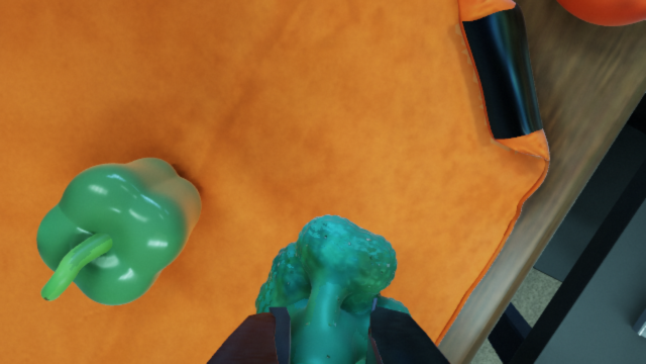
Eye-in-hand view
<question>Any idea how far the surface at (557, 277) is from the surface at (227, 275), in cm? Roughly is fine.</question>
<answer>The distance separating the surface at (557, 277) and the surface at (227, 275) is roughly 82 cm.</answer>
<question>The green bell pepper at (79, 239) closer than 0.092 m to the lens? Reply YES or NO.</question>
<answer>NO.</answer>
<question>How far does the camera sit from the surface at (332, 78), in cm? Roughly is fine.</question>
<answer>The distance between the lens and the surface at (332, 78) is 20 cm.</answer>
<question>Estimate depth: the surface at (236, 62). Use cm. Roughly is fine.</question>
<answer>The surface at (236, 62) is at a depth of 20 cm.</answer>
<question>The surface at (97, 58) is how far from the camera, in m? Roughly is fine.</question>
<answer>The surface at (97, 58) appears at a camera distance of 0.20 m.</answer>
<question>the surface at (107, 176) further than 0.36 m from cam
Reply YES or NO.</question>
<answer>NO.</answer>
